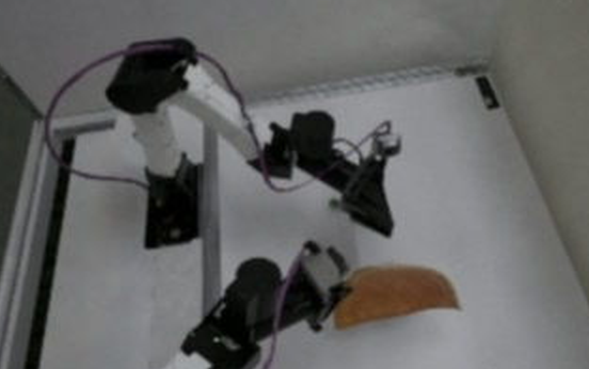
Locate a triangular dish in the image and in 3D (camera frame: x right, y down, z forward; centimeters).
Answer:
(416,288), at (21.4, 17.9, 79.1)

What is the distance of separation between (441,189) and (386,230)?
0.302 m

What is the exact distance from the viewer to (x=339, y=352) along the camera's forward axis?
0.855 m

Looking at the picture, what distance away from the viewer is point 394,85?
1235mm

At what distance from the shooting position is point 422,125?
1125 mm

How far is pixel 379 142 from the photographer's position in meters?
0.807

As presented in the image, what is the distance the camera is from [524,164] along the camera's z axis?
1.031 metres

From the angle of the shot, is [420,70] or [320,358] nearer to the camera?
[320,358]

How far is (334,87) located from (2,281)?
88.8cm

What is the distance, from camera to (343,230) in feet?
3.262

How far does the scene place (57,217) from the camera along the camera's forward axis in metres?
1.152

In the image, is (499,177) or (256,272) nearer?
(256,272)

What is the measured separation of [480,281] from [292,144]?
46.4 cm

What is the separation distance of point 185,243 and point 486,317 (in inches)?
24.78

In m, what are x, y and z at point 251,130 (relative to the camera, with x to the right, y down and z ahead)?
(-0.066, -0.086, 0.765)

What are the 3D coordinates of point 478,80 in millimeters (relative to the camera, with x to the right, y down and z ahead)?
(472, -265, 1183)

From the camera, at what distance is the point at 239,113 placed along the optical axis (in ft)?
2.510
